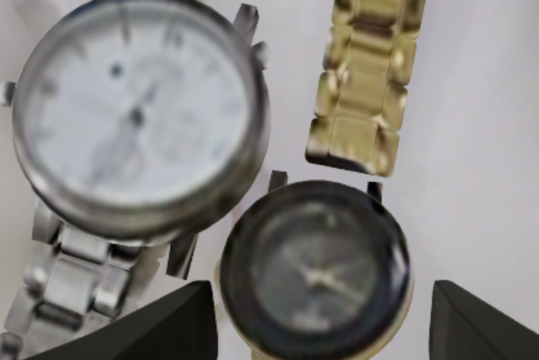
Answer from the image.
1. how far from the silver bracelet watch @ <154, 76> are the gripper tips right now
The distance separating the silver bracelet watch @ <154, 76> from the fingertips is 0.046 m.
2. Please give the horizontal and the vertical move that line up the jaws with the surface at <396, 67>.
The planar move that aligns the end effector with the surface at <396, 67> is 0.013 m right and 0.035 m up.
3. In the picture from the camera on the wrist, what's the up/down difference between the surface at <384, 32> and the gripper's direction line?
In the wrist view, the vertical jog that puts the tool tip in line with the surface at <384, 32> is 0.041 m up.
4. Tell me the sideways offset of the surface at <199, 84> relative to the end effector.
The side offset from the fingertips to the surface at <199, 84> works out to 0.018 m left.
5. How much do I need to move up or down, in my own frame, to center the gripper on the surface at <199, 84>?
In the tool frame, the up-or-down offset from the tool line to the surface at <199, 84> is 0.037 m up.
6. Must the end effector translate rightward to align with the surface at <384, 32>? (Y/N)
Y
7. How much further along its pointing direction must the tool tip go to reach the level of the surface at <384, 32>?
The along-axis distance from the fingertips to the surface at <384, 32> works out to 0.026 m.
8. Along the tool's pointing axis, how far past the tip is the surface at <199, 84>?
The along-axis distance from the fingertips to the surface at <199, 84> works out to 0.008 m.
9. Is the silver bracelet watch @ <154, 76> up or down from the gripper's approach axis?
In the tool frame, the vertical direction toward the silver bracelet watch @ <154, 76> is up.
